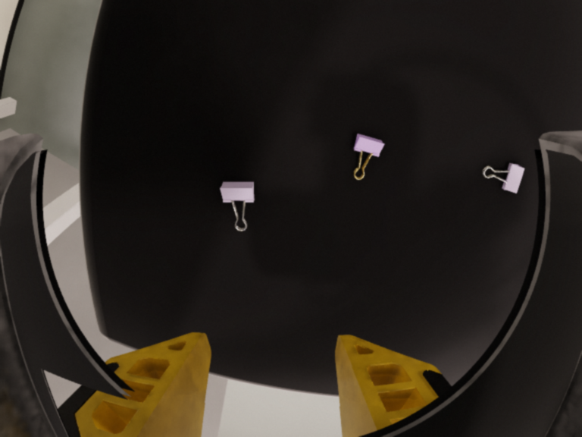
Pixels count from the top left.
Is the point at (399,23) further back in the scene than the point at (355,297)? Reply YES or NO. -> NO
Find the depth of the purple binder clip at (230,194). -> around 174 mm
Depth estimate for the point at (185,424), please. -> around 71 mm
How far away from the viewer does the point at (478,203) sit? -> around 180 mm
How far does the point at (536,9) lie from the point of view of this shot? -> around 110 mm
